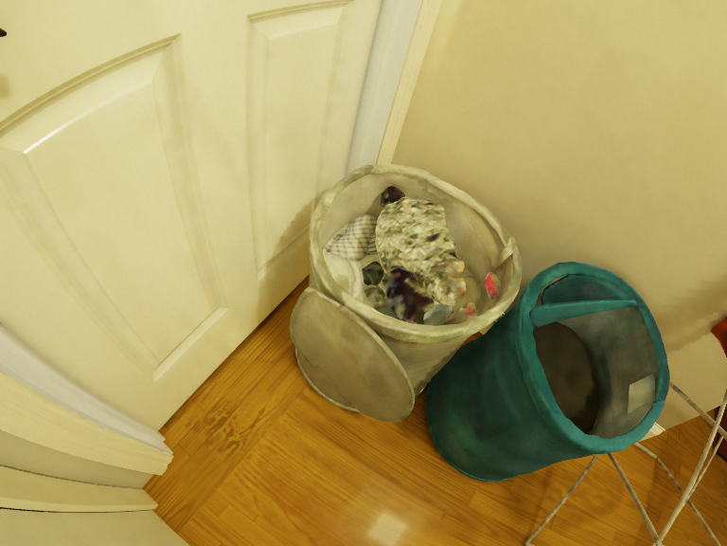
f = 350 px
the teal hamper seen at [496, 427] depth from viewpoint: 632 mm
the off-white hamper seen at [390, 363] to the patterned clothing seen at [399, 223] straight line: 324 mm
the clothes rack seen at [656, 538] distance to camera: 375 mm
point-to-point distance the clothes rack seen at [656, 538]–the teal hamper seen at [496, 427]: 452 mm
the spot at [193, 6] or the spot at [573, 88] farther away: the spot at [573, 88]
